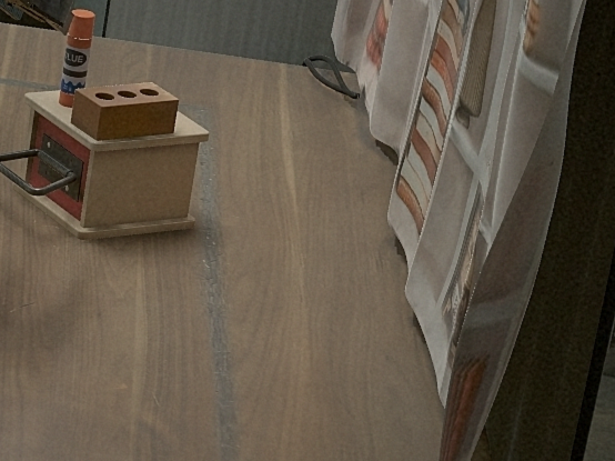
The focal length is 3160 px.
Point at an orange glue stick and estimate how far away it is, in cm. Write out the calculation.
Position in the image: (81, 53)
Edge pixels: (69, 107), (79, 38)
Apparent size = √((79 − 69)² + (107 − 38)²) = 70 px
Physical size ≈ 7.8 cm
Depth = focal length × physical size ÷ apparent size = 3160 × 7.8 ÷ 70 = 352.1 cm
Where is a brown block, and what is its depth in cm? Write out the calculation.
Position in the image: (150, 101)
Edge pixels: (71, 116), (177, 106)
Apparent size = √((177 − 71)² + (116 − 106)²) = 106 px
Physical size ≈ 11.4 cm
Depth = focal length × physical size ÷ apparent size = 3160 × 11.4 ÷ 106 = 339.8 cm
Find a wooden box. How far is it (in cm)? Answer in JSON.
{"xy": [143, 203], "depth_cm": 339.9}
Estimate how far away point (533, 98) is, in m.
2.769
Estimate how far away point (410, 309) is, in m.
3.323
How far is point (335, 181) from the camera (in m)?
3.639
